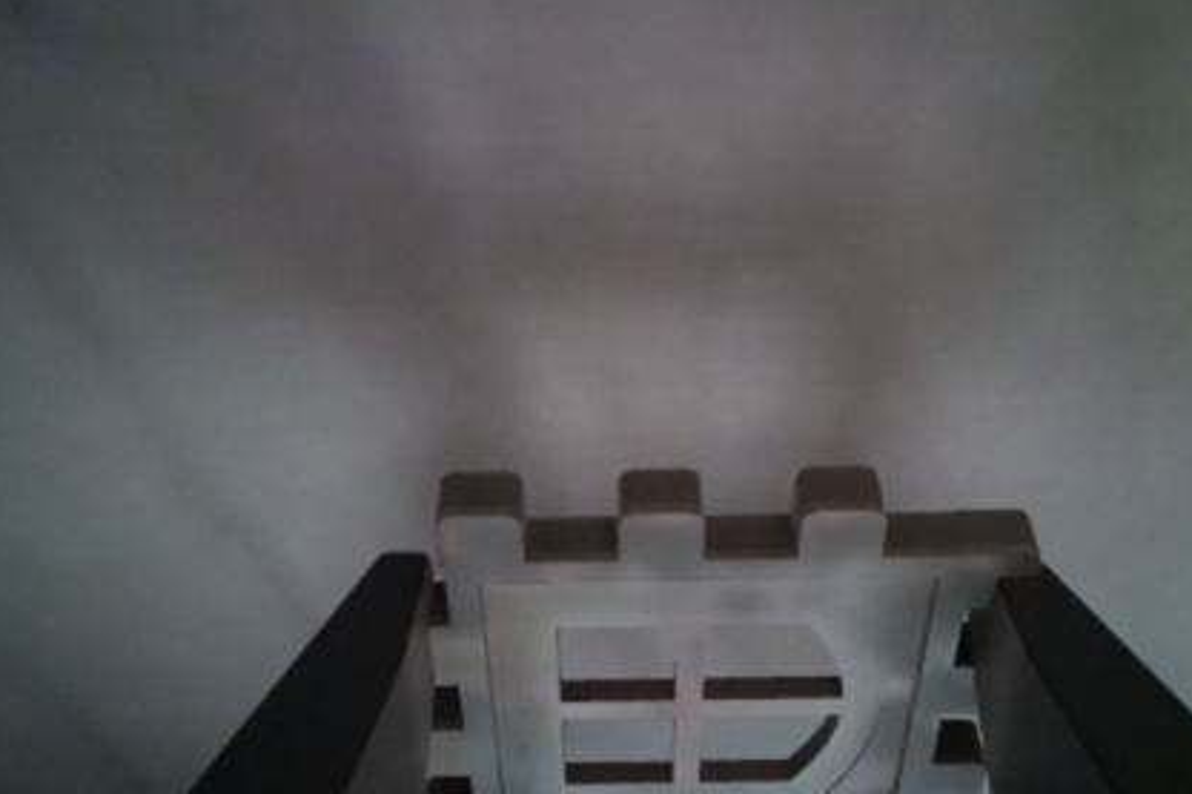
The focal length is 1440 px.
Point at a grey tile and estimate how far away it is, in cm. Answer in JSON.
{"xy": [531, 589], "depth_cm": 12.0}
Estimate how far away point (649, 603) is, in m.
0.12
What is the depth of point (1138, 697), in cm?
10.4
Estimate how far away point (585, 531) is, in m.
0.12
